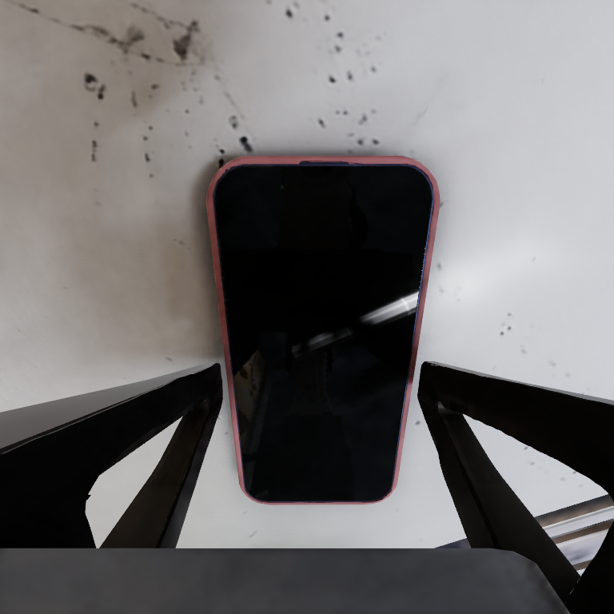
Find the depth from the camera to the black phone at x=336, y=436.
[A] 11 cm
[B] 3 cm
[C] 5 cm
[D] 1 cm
[A] 11 cm

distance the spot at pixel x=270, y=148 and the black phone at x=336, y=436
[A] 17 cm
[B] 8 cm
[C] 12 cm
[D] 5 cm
[C] 12 cm

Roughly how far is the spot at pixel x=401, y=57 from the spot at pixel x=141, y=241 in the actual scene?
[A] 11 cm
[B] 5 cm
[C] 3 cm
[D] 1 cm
[A] 11 cm

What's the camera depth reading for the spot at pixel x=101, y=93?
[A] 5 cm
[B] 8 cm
[B] 8 cm

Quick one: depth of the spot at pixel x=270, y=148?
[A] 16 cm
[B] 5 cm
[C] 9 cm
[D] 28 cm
[C] 9 cm

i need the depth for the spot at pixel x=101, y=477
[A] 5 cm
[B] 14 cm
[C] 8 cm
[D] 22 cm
[B] 14 cm

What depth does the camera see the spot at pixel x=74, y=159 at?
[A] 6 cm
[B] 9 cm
[B] 9 cm

